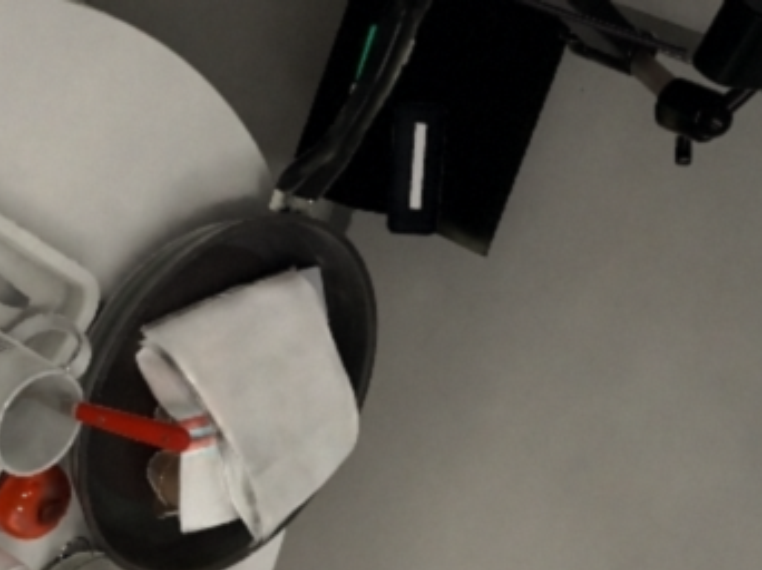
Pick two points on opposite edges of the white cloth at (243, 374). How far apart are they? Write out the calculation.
Physical size ≈ 18.2 cm
Edge pixels: (221, 292), (283, 518)
Size in the image = √((283 − 221)² + (518 − 292)²) = 234 px
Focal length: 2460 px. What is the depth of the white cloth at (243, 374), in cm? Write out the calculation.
Distance from the camera = focal length × physical size / size in the image = 2460 × 18.2 / 234 = 191.3 cm
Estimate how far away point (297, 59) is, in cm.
229.8
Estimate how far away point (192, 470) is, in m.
1.888
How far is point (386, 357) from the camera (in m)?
2.211
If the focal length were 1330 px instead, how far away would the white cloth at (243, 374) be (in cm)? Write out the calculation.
Distance from the camera = focal length × physical size / size in the image = 1330 × 18.2 / 234 = 103.4 cm
